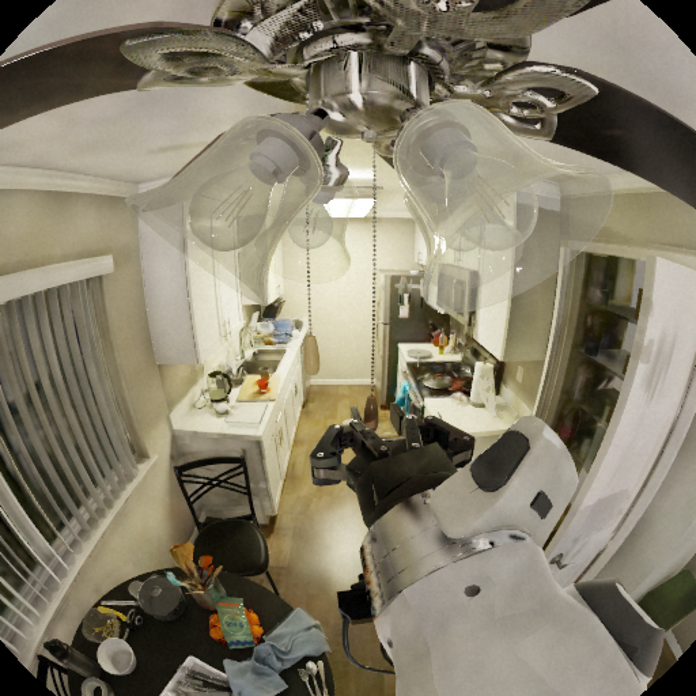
Query: In this image, which is closer: point (419,528) or the black chair at (230,544)?
Result: Point (419,528)
Query: What's the distance between the ceiling fan blades at (207,48) and the vertical blinds at (63,276)? In mm, please.
Result: ~1261 millimeters
Query: how far apart point (159,302) and the blue towel at (307,639)
In mm, please.
Result: ~1775 millimeters
Query: distance camera the blue towel at (307,639)
In mm, please.
Result: ~757 millimeters
Query: How much farther into the scene does point (196,556) lie than point (685,437)? In mm, please.
Result: ~706 millimeters
Query: How far off is point (685,437) from the black chair at (230,544)? In mm, please.
Result: ~2208 millimeters
Query: How far away does the ceiling fan blades at (207,48) sit from the point where this was shot? In mm, please.
Result: ~118 millimeters
